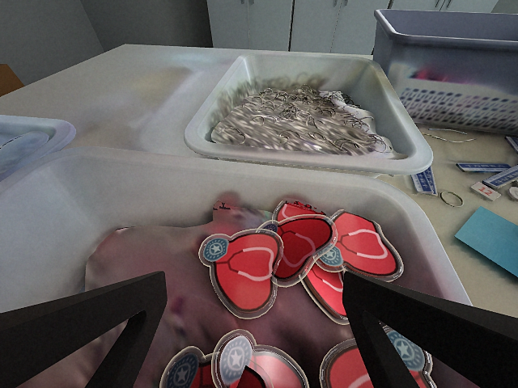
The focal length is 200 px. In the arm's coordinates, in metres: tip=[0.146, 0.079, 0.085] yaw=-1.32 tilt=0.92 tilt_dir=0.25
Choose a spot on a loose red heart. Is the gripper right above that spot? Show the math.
Loose red heart: at (246, 266)
Where the gripper would land: (255, 310)
Error right in the image ~ -0.006 m
Error up in the image ~ 0.024 m
Image right, in the arm's axes = (cos(yaw), sin(yaw)) = (cos(-1.32), sin(-1.32)) = (0.248, -0.969)
Image up, in the arm's axes = (-sin(yaw), cos(yaw)) = (0.969, 0.248)
Move = error right * image right + error up * image up = -0.006 * (0.248, -0.969) + 0.024 * (0.969, 0.248) = (0.022, 0.012) m
New position = tip + move = (0.146, 0.079) + (0.022, 0.012) = (0.168, 0.091) m
Distance to move = sqrt(0.022**2 + 0.012**2) = 0.025 m
Lined up (within 0.02 m)? 0.025 >= 0.02, so no
